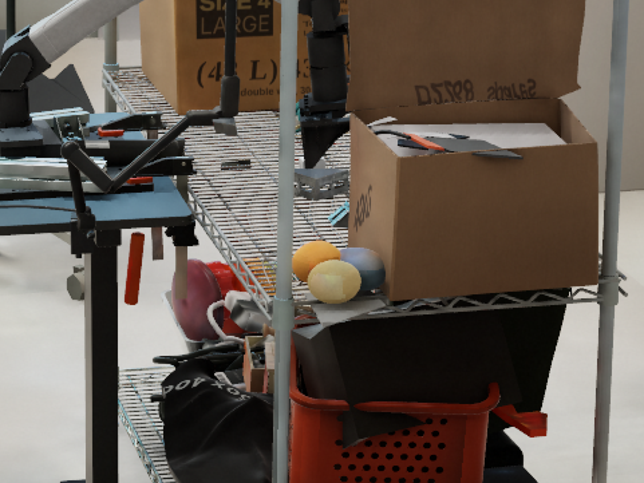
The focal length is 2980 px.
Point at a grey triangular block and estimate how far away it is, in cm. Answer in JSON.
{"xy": [330, 175], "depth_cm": 468.3}
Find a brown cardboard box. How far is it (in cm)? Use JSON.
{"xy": [492, 19], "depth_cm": 441.0}
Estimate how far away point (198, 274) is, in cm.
539.4
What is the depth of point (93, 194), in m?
4.551
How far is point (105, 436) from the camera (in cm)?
479.4
